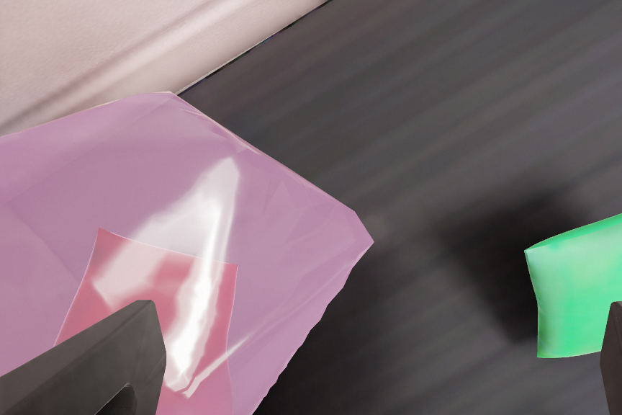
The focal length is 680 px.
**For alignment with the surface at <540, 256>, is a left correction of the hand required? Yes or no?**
No.

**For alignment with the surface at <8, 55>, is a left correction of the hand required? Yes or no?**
Yes.

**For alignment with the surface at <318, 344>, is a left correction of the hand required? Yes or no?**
Yes.

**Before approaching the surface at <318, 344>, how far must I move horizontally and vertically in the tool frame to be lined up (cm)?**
2.0 left, 6.9 down

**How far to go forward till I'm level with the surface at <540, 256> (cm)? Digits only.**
3.6

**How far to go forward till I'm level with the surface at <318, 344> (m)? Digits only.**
0.071

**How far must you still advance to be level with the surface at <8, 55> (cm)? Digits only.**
5.3

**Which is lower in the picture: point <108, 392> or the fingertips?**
Point <108, 392>.

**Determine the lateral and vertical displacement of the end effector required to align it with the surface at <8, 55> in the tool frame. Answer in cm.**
8.3 left, 3.0 up

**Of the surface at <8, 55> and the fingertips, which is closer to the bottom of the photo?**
The fingertips.

